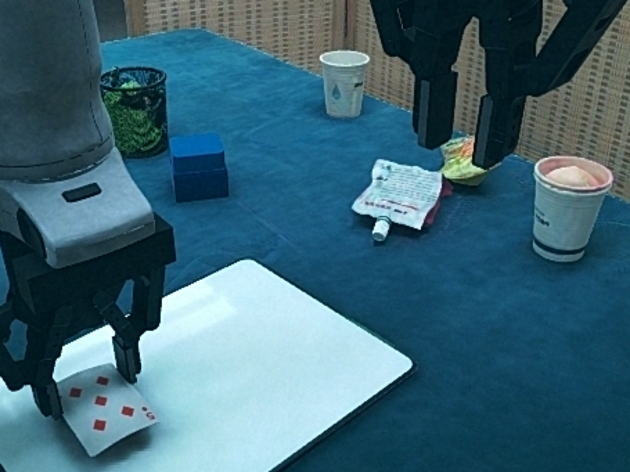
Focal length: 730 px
The camera sees the mesh container located at (151, 86) at a depth of 91.8 cm.
Looking through the camera, the white cup located at (352, 68) is about 103.8 cm away.
When the playing card located at (89, 413) and point (190, 223) are compared by distance to the camera, the closer is the playing card located at (89, 413).
The distance from the camera to point (267, 273) is 72.5 cm.
In camera coordinates, the blue block located at (204, 169) has a depth of 84.5 cm.
The depth of point (410, 244) is 78.3 cm.
From where the picture was taken, point (292, 463) is about 52.5 cm away.
A string stretched from the blue block located at (204, 169) to the playing card located at (89, 413) would measure 37.5 cm.
